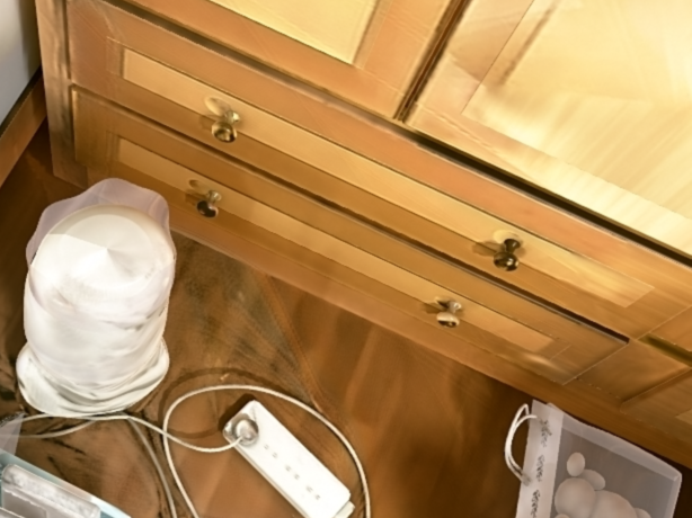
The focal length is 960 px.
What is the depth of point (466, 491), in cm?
140.8
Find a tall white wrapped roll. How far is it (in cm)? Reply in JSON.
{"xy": [99, 345], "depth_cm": 104.0}
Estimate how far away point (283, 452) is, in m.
1.359
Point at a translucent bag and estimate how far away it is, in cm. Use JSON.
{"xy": [600, 491], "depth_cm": 137.6}
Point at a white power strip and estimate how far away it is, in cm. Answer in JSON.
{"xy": [292, 466], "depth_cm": 135.3}
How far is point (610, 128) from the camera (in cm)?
87.3
